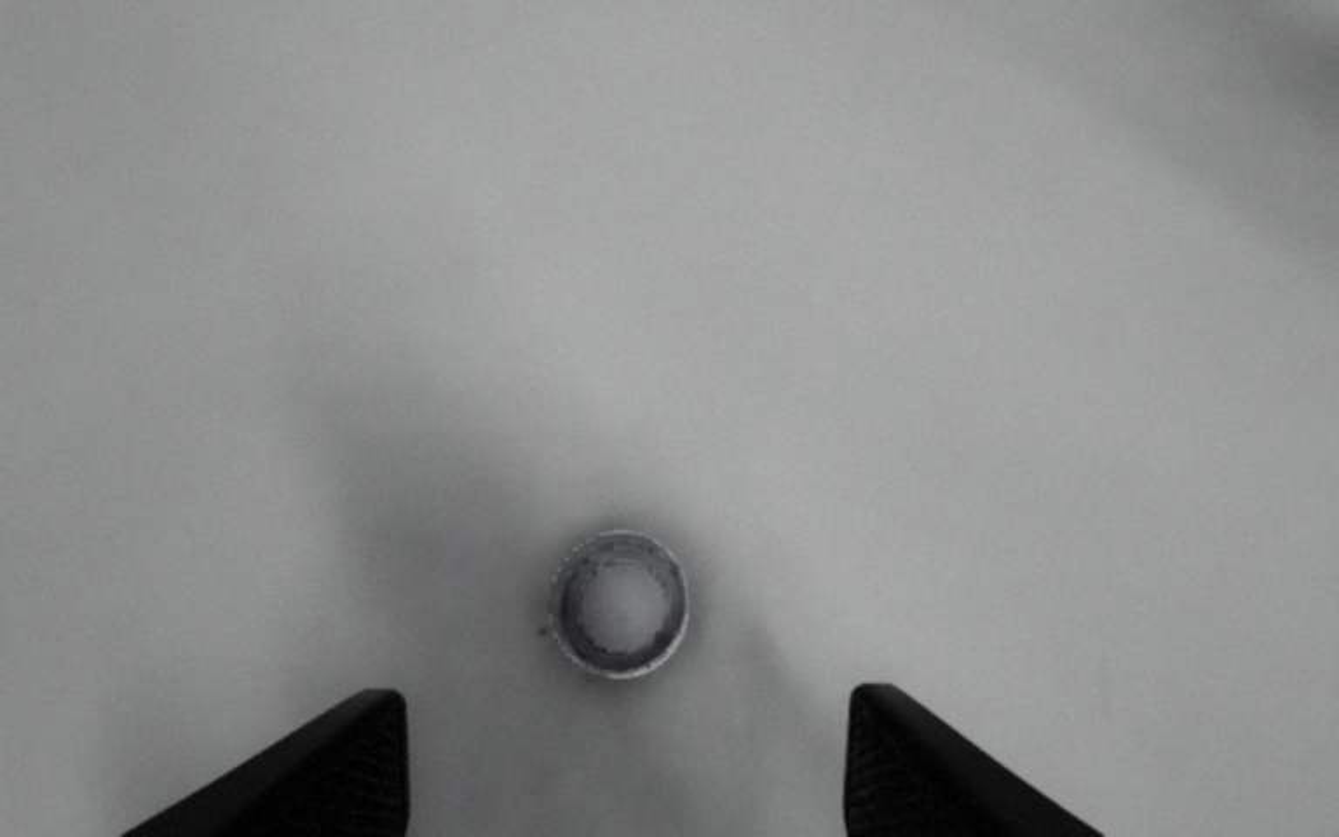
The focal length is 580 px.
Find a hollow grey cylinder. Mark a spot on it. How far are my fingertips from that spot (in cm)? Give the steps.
Where the fingertips would meet: at (627, 746), depth ≈ 8.1 cm
Hollow grey cylinder: at (638, 598), depth ≈ 13.6 cm
Forward = object depth − fingertip depth = 13.6 − 8.1 = 5.5 cm
Right of the fingertips ≈ -0.1 cm
Down from the fingertips ≈ -0.4 cm
Straight-line distance = √(forward² + right² + down²) = √(5.5² + (-0.1)² + (-0.4)²) = 5.5 cm
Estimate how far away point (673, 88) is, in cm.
22.6
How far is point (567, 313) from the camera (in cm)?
17.7
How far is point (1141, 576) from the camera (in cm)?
14.1
